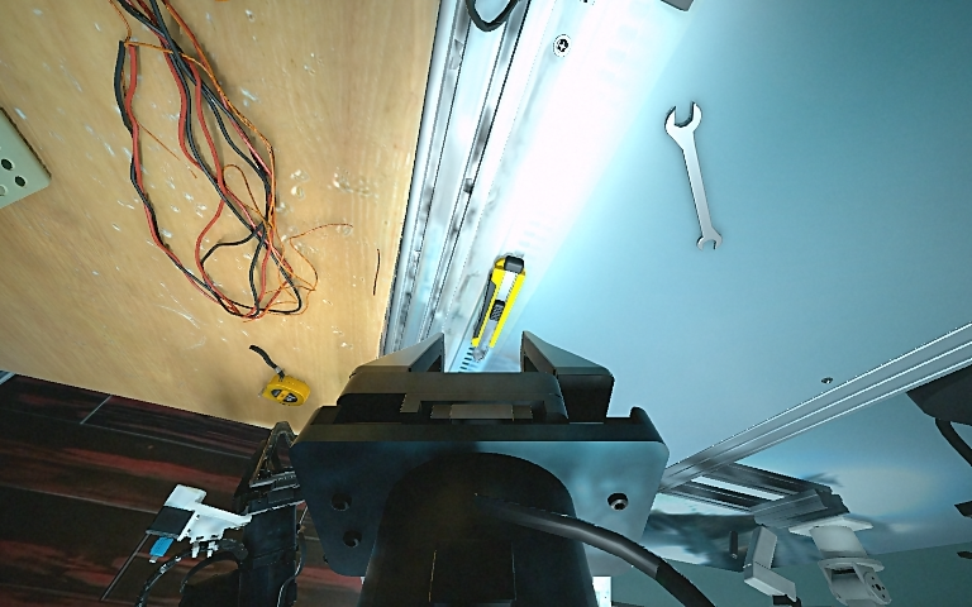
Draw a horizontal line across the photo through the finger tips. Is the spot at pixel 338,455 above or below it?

The spot at pixel 338,455 appears below the finger tips in the photo.

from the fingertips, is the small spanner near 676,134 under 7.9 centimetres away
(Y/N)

N.

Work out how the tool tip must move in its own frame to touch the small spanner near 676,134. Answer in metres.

The gripper should go 0.13 metres right, 0.11 metres up and 0.08 metres forward.

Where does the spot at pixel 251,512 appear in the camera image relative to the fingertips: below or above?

The spot at pixel 251,512 appears below the fingertips in the camera image.

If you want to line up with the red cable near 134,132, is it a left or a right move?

I'm going with left.

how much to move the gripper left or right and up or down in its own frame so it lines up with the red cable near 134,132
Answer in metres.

The sideways and vertical offset from the gripper's axis to the red cable near 134,132 is 0.28 metres left and 0.11 metres up.

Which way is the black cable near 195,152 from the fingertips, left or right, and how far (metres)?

Estimate: 0.23 metres left.

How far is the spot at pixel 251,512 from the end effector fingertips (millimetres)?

That's about 396 millimetres.

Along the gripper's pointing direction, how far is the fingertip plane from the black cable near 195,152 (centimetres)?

Looks like 13 centimetres.

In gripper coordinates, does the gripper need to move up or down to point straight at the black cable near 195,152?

In the end effector's frame, pointing straight at the black cable near 195,152 requires the gripper to move up.

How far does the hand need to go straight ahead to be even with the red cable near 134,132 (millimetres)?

Approx. 130 millimetres.

